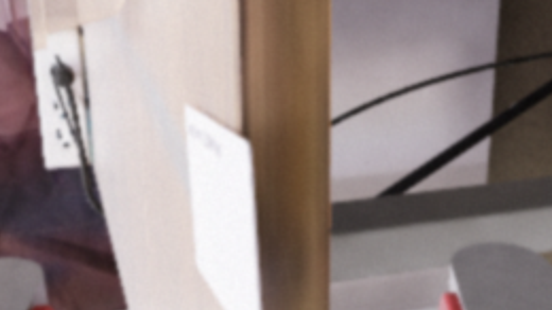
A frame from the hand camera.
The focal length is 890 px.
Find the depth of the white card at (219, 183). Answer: 238 mm
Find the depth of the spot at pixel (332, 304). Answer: 1932 mm
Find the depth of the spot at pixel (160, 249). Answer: 410 mm
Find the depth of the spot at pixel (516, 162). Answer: 1791 mm
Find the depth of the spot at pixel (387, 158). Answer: 1848 mm
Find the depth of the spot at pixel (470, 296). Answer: 163 mm
